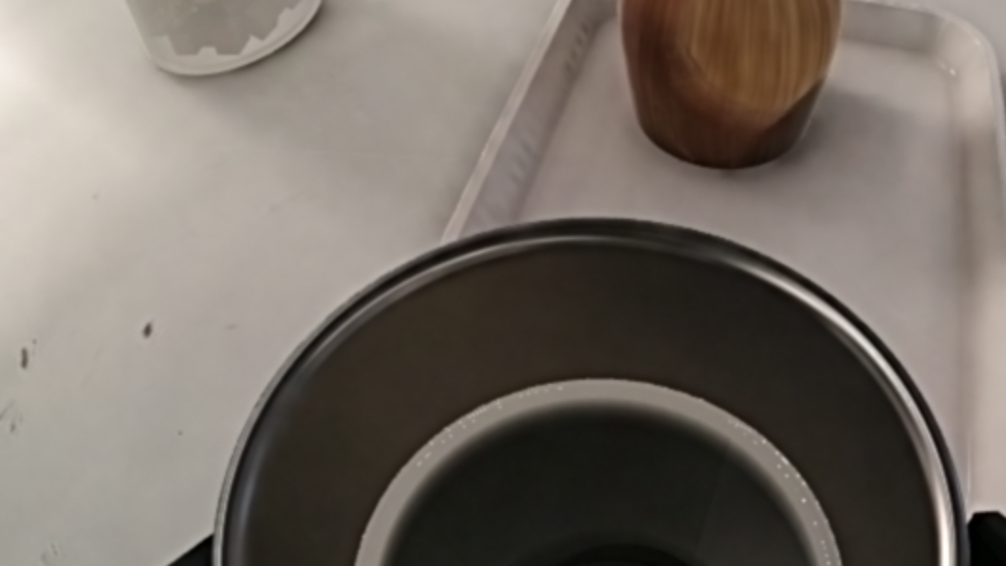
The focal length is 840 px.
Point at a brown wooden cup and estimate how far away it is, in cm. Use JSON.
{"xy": [767, 6], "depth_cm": 24.2}
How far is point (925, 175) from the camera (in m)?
0.290
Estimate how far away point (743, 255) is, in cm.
11.4
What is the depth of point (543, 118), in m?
0.303
